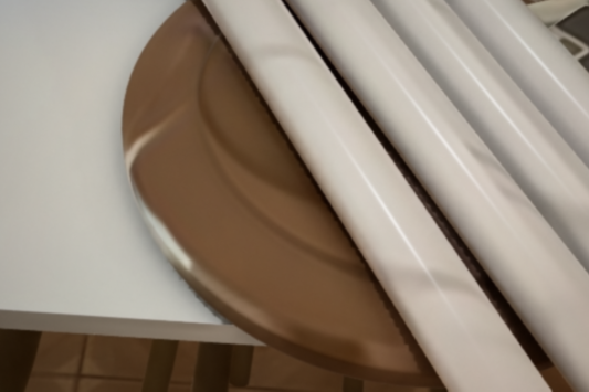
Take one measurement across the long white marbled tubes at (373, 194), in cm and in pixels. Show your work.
Physical span ≈ 3.7 cm
Endpoints: (339, 218), (402, 175)
Span in the image = √((402 - 339)² + (218 - 175)²) = 76 px
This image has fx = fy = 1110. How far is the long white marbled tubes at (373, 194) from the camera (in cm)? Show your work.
Depth = focal length × physical span / span in the image = 1110 × 3.7 / 76 = 54.0 cm
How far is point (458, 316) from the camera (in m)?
0.481
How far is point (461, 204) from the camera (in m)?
0.532
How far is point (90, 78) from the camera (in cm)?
63.8
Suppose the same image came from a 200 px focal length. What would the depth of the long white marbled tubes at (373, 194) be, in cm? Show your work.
Depth = focal length × physical span / span in the image = 200 × 3.7 / 76 = 9.7 cm
